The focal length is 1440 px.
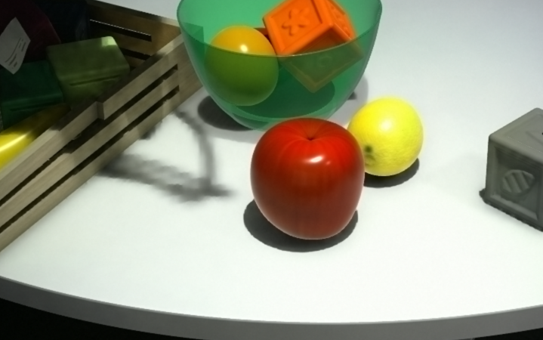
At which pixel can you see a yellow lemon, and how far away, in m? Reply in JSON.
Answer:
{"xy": [387, 124], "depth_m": 0.989}

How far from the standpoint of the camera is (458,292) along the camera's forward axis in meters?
0.91

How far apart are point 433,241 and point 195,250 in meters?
0.16

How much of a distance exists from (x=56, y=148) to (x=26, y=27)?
0.382ft

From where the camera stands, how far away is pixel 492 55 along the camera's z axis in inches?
46.01

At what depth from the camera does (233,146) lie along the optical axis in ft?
3.48

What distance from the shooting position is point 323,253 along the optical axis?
3.105 ft

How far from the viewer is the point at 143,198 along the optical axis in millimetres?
1007

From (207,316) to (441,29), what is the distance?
41.9 cm

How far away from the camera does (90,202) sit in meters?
1.00

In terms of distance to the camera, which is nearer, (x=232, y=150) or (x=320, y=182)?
(x=320, y=182)

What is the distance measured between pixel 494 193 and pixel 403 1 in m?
0.32

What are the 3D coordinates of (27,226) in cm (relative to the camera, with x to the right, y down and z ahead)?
(-16.6, 3.8, 97.6)

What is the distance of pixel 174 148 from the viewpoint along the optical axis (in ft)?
3.48

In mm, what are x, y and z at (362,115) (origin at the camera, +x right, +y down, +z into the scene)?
(63, -38, 1002)

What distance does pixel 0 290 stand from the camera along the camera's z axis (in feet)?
3.09

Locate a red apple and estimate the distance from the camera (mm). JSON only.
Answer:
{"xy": [284, 171], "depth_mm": 916}

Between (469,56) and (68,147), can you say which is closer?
(68,147)

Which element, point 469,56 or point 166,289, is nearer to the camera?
point 166,289
